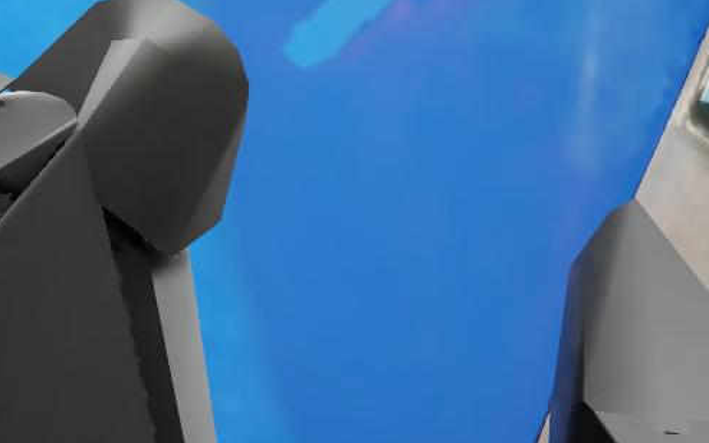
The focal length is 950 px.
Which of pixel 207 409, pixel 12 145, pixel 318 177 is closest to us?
pixel 12 145

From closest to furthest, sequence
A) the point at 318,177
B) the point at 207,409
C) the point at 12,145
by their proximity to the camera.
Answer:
the point at 12,145 → the point at 207,409 → the point at 318,177

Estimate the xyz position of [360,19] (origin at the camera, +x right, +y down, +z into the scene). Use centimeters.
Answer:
(0.1, -3.3, 15.8)

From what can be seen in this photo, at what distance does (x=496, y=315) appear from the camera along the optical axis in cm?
15.4

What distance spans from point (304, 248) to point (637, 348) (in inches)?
3.49

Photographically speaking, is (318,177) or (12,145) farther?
(318,177)

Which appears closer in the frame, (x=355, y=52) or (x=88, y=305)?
(x=88, y=305)

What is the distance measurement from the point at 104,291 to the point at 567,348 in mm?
33

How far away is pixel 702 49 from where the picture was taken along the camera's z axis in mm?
189

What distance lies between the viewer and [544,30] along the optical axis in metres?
0.17

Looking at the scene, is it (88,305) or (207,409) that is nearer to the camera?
(88,305)

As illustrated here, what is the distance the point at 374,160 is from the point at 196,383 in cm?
8.7

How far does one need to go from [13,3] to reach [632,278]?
104mm

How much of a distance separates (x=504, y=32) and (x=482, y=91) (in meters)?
0.01

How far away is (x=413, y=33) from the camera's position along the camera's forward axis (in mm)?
161

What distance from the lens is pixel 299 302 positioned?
0.14m

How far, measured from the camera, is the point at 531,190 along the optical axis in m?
0.16

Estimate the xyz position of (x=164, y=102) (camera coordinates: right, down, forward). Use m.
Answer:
(-0.009, -0.006, 0.047)

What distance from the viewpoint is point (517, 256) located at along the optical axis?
0.519 ft

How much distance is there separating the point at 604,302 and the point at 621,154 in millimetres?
113

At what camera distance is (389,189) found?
15.2 centimetres

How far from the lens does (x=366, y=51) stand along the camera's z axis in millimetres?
157

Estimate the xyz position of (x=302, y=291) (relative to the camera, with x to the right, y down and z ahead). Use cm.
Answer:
(-0.8, 1.0, 14.3)
